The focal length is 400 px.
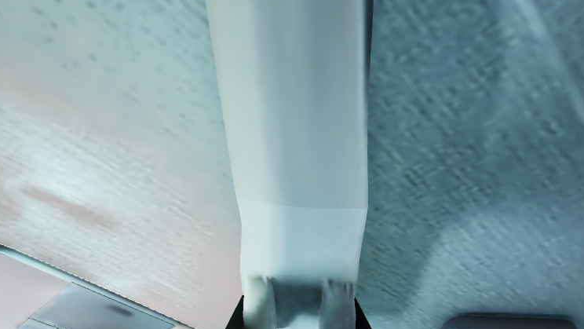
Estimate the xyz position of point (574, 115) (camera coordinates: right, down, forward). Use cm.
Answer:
(9.8, -1.7, 14.0)

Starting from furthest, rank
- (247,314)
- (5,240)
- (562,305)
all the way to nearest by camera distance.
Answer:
1. (562,305)
2. (5,240)
3. (247,314)

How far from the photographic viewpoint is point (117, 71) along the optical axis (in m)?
0.13

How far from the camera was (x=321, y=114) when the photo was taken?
9.2cm

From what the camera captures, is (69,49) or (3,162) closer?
(69,49)

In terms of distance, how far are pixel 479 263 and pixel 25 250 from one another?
0.714 feet

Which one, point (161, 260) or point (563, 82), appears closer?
point (563, 82)

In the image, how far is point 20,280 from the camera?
0.21m

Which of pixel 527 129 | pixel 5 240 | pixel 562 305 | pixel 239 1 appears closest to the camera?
pixel 239 1

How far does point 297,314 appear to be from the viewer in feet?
0.45

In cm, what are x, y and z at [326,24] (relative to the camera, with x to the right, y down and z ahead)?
(0.7, -2.9, 8.5)

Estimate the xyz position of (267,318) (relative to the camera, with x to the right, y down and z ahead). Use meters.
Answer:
(-0.007, 0.046, 0.121)

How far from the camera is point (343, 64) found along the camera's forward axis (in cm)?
8.7

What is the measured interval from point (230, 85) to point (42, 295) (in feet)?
0.63

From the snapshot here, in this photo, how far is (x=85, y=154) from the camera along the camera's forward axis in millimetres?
152

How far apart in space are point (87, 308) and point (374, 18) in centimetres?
21.3

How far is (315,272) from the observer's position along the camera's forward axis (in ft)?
0.39

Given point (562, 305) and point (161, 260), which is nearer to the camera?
point (161, 260)

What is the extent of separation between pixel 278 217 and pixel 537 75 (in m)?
0.10

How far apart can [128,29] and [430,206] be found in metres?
0.13

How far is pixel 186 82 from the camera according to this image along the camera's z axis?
13.2 cm

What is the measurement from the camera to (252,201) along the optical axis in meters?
0.10

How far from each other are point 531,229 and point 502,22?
104 millimetres
